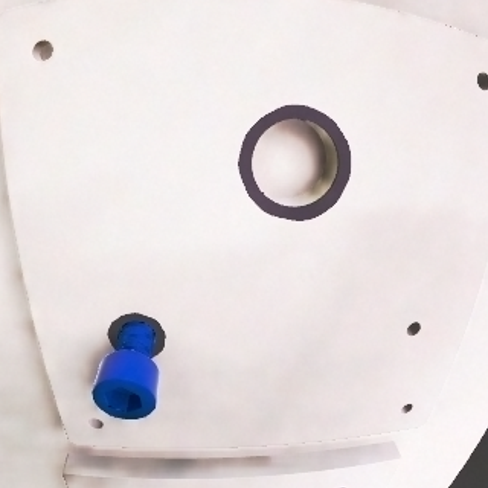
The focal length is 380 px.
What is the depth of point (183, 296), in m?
0.079
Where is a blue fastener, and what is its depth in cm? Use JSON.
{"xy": [134, 388], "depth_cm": 6.6}
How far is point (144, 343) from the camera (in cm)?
7.8
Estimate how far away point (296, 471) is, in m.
0.109
